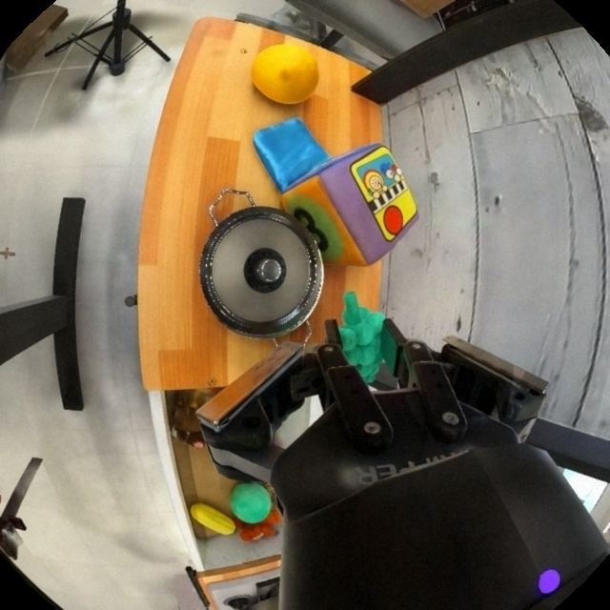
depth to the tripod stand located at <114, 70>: 18 inches.
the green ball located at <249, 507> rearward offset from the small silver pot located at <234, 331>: 4 inches.
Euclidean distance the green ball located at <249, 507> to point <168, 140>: 17 inches.
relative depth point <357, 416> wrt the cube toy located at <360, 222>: -4 inches.
